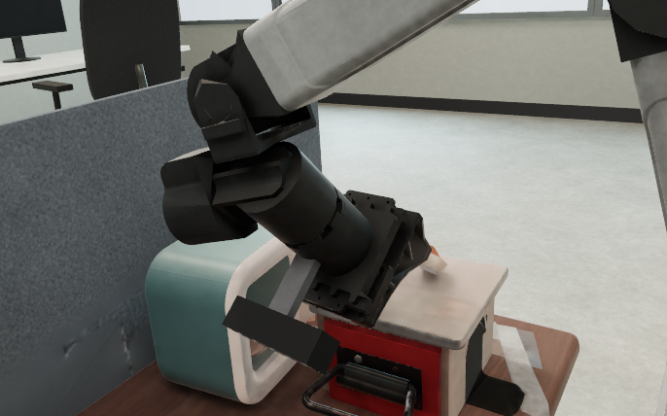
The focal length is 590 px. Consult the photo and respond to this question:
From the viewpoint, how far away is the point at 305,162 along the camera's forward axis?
15.47 inches

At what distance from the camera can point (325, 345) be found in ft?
1.332

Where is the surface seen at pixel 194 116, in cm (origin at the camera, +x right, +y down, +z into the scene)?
(-9.1, -6.0, 38.5)

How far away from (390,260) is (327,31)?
0.666 ft

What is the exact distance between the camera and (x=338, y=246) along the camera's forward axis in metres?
0.430

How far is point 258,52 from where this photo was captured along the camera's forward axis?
0.347 metres

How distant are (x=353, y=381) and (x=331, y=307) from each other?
12.2cm

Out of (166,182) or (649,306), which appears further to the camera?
(649,306)

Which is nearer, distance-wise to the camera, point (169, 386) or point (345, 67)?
point (345, 67)

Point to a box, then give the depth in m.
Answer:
[459, 290], 0.558 m

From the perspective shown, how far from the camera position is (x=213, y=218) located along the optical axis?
0.418 meters

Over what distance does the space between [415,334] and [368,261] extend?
3.70 inches

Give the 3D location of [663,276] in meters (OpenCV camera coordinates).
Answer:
(1.168, 0.242, 2.103)

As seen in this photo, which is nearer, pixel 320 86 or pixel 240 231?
pixel 320 86

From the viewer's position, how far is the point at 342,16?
1.067 feet

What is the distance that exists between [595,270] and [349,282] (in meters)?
1.971

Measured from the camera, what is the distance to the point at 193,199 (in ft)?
1.387

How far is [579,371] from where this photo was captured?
5.365 ft
